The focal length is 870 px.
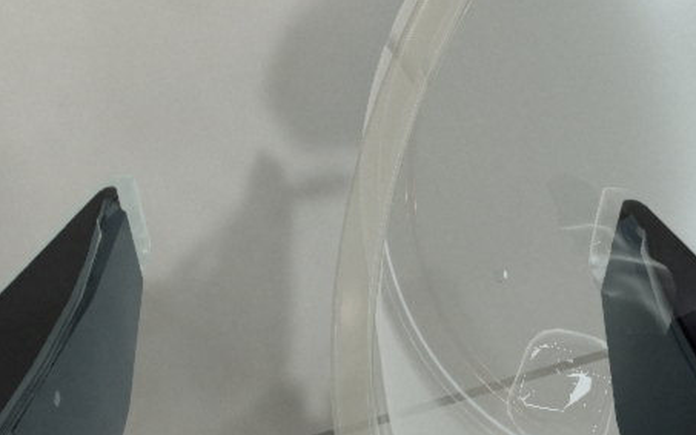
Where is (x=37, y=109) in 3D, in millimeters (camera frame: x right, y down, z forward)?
(-54, -19, 151)

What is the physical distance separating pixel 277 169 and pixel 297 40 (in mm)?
23

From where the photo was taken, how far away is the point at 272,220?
0.158 meters

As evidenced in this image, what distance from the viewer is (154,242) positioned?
0.158 m

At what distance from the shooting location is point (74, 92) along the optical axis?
150mm

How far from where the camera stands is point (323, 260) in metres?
0.161

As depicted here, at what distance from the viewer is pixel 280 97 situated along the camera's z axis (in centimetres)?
15.2

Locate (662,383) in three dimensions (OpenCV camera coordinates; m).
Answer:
(0.028, 0.015, 0.077)

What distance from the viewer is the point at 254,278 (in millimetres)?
161

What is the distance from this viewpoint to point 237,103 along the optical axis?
0.152m

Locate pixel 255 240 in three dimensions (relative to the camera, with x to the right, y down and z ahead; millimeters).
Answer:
(-17, 4, 159)

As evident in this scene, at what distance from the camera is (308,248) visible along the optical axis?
160 mm

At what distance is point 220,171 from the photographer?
0.155 meters
